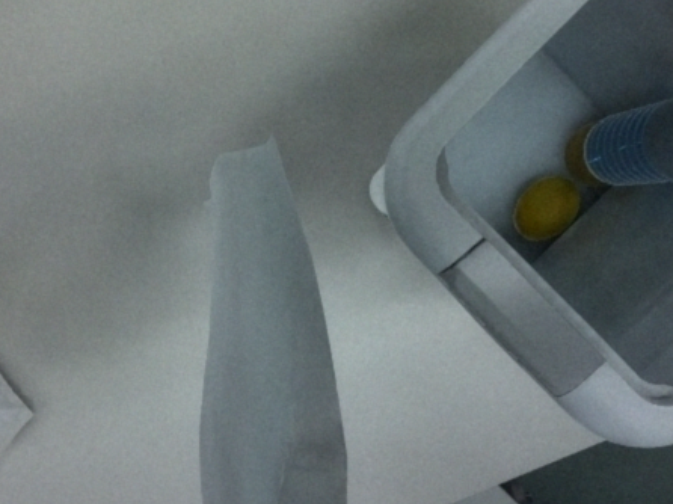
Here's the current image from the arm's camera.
far object the spot at 12,464 vs the spot at 233,445: spot at 12,464
far object the spot at 225,62 vs the white plastic bag located at 267,353: spot at 225,62
far object the spot at 2,36 vs the spot at 316,385: spot at 2,36
the spot at 46,447 distance to camera (cm): 63.4
distance the white plastic bag located at 267,353 to the spot at 2,36 (cm): 62.0
the spot at 388,332 distance from lens (cm): 63.8
3D dist the spot at 225,62 to the spot at 388,332 (cm): 29.1
